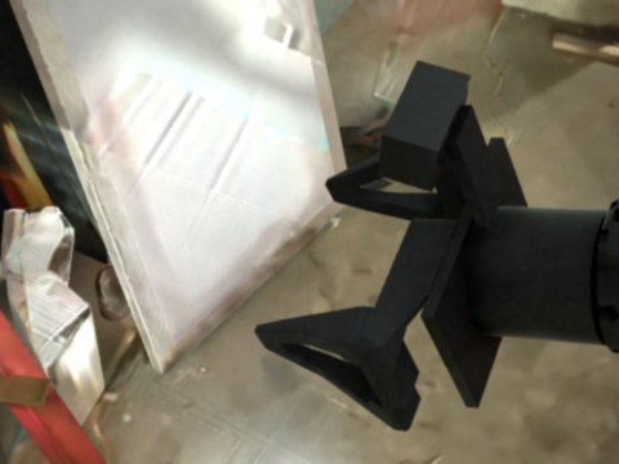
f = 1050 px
Of the point at (x=281, y=237) and the point at (x=70, y=62), the one sitting further away is the point at (x=281, y=237).
Relative to the camera, the point at (x=426, y=240) sits at a depth of 0.45m.
From the lens, the point at (x=386, y=380) is about 0.44m away.
Out of the point at (x=161, y=111) and the point at (x=254, y=246), the one further from the camera is the point at (x=254, y=246).
